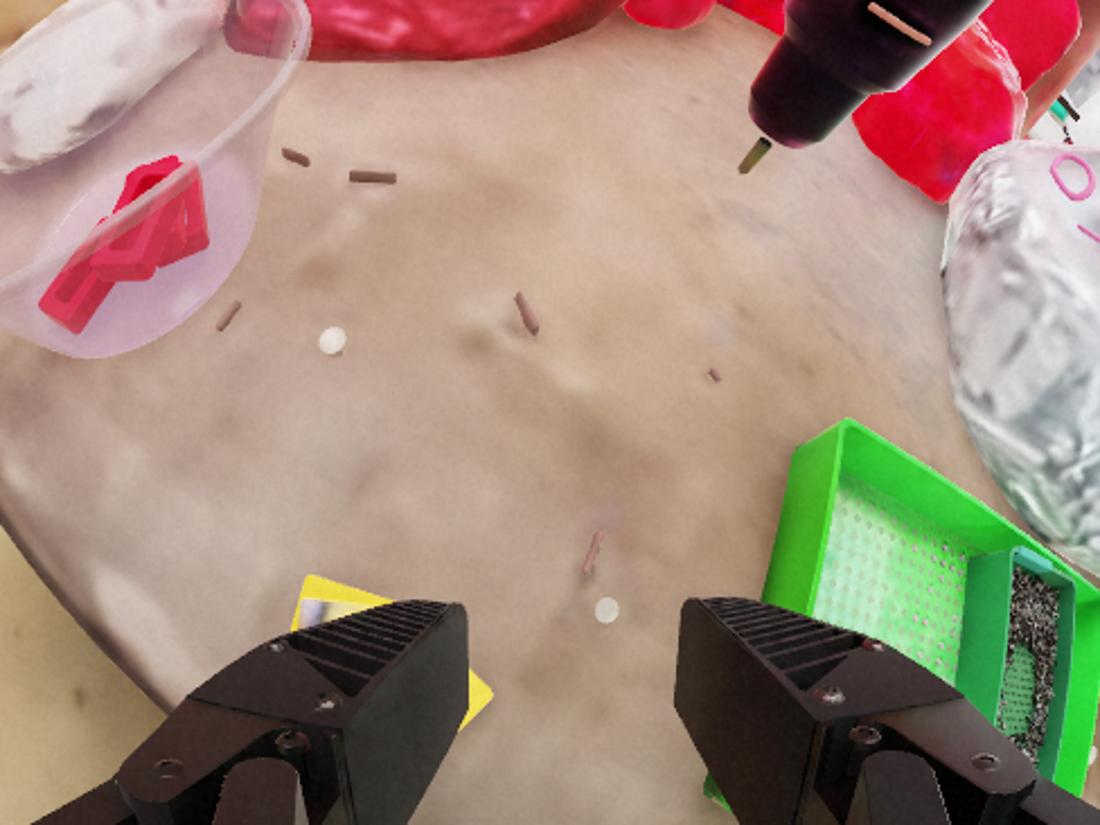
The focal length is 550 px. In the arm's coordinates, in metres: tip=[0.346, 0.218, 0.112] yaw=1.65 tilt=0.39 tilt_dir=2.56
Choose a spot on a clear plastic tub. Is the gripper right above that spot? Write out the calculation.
Clear plastic tub: pixel (7, 219)
Where the gripper would land: (530, 639)
Offset right in the image ≈ -0.234 m
Offset up in the image ≈ 0.140 m
Image right, in the arm's axes = (cos(yaw), sin(yaw)) = (cos(1.65), sin(1.65)) = (-0.079, 0.997)
Image up, in the arm's axes = (-sin(yaw), cos(yaw)) = (-0.997, -0.079)
Move = offset right · image right + offset up · image up = -0.234 · (-0.079, 0.997) + 0.140 · (-0.997, -0.079) = (-0.121, -0.244) m
Target = tip + move = (0.346, 0.218) + (-0.121, -0.244) = (0.225, -0.026) m
Length of the move = √((-0.121)² + (-0.244)²) = 0.272 m
Lined up (within 0.02 m)? 0.272 ≥ 0.02, so no
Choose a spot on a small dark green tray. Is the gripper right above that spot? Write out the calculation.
Small dark green tray: pixel (983, 569)
Where the gripper would land: (530, 639)
Offset right in the image ≈ 0.203 m
Offset up in the image ≈ 0.016 m
Image right, in the arm's axes = (cos(yaw), sin(yaw)) = (cos(1.65), sin(1.65)) = (-0.079, 0.997)
Image up, in the arm's axes = (-sin(yaw), cos(yaw)) = (-0.997, -0.079)
Move = offset right · image right + offset up · image up = 0.203 · (-0.079, 0.997) + 0.016 · (-0.997, -0.079) = (-0.032, 0.201) m
Target = tip + move = (0.346, 0.218) + (-0.032, 0.201) = (0.314, 0.419) m
Length of the move = √((-0.032)² + 0.201²) = 0.204 m
Lined up (within 0.02 m)? 0.204 ≥ 0.02, so no
